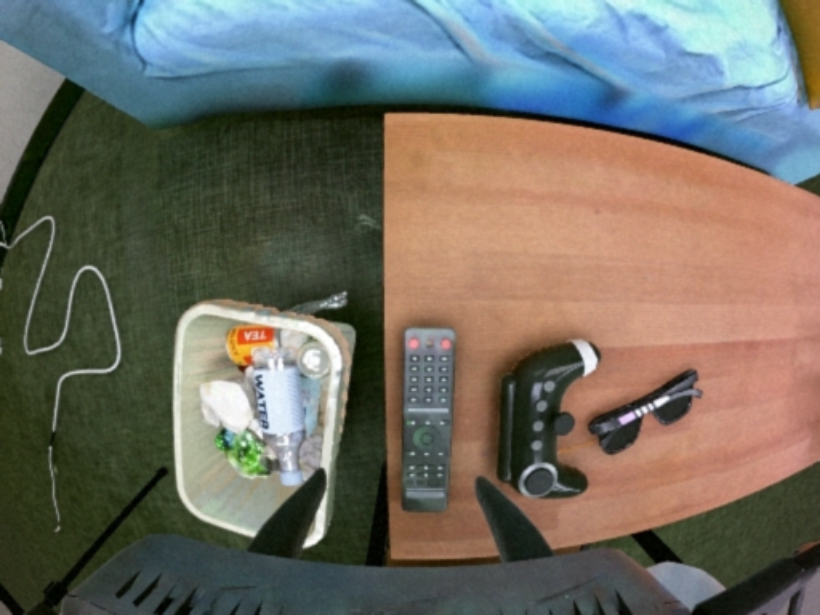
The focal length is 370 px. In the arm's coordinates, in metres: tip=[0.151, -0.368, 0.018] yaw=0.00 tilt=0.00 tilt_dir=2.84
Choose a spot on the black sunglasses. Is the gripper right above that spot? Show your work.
Black sunglasses: at (625, 428)
Spot straight below the gripper: (404, 414)
Error right in the picture ≈ 0.227 m
Error up in the picture ≈ -0.034 m
Picture right, in the arm's axes = (cos(yaw), sin(yaw)) = (cos(0.00), sin(0.00)) = (1.000, 0.000)
Picture up, in the arm's axes = (-sin(yaw), cos(yaw)) = (0.000, 1.000)
Move = error right × picture right + error up × picture up = 0.227 × (1.000, 0.000) + (-0.034) × (0.000, 1.000) = (0.227, -0.034) m
Target = tip + move = (0.151, -0.368) + (0.227, -0.034) = (0.378, -0.402) m
Distance to move = √(0.227² + (-0.034)²) = 0.230 m
Lined up (within 0.02 m)? 0.230 ≥ 0.02, so no
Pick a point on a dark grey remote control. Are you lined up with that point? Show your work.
Dark grey remote control: at (434, 457)
Spot straight below the gripper: (404, 414)
Error right in the picture ≈ 0.027 m
Error up in the picture ≈ -0.042 m
Picture right, in the arm's axes = (cos(yaw), sin(yaw)) = (cos(0.00), sin(0.00)) = (1.000, 0.000)
Picture up, in the arm's axes = (-sin(yaw), cos(yaw)) = (0.000, 1.000)
Move = error right × picture right + error up × picture up = 0.027 × (1.000, 0.000) + (-0.042) × (0.000, 1.000) = (0.027, -0.042) m
Target = tip + move = (0.151, -0.368) + (0.027, -0.042) = (0.178, -0.410) m
Distance to move = √(0.027² + (-0.042)²) = 0.050 m
Lined up (within 0.02 m)? 0.050 ≥ 0.02, so no
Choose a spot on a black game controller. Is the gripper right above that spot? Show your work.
Black game controller: at (521, 422)
Spot straight below the gripper: (404, 414)
Error right in the picture ≈ 0.101 m
Error up in the picture ≈ -0.006 m
Picture right, in the arm's axes = (cos(yaw), sin(yaw)) = (cos(0.00), sin(0.00)) = (1.000, 0.000)
Picture up, in the arm's axes = (-sin(yaw), cos(yaw)) = (0.000, 1.000)
Move = error right × picture right + error up × picture up = 0.101 × (1.000, 0.000) + (-0.006) × (0.000, 1.000) = (0.101, -0.006) m
Target = tip + move = (0.151, -0.368) + (0.101, -0.006) = (0.252, -0.374) m
Distance to move = √(0.101² + (-0.006)²) = 0.101 m
Lined up (within 0.02 m)? 0.101 ≥ 0.02, so no
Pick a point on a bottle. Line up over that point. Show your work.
Bottle: at (282, 404)
Spot straight below the gripper: (404, 414)
Error right in the picture ≈ -0.163 m
Error up in the picture ≈ -0.041 m, ignoring height (the point only appears above the landing spot because of the viewpoint)
Picture right, in the arm's axes = (cos(yaw), sin(yaw)) = (cos(0.00), sin(0.00)) = (1.000, 0.000)
Picture up, in the arm's axes = (-sin(yaw), cos(yaw)) = (0.000, 1.000)
Move = error right × picture right + error up × picture up = -0.163 × (1.000, 0.000) + (-0.041) × (0.000, 1.000) = (-0.163, -0.041) m
Target = tip + move = (0.151, -0.368) + (-0.163, -0.041) = (-0.012, -0.409) m
Distance to move = √((-0.163)² + (-0.041)²) = 0.168 m
Already lined up (within 0.02 m)? 0.168 ≥ 0.02, so no
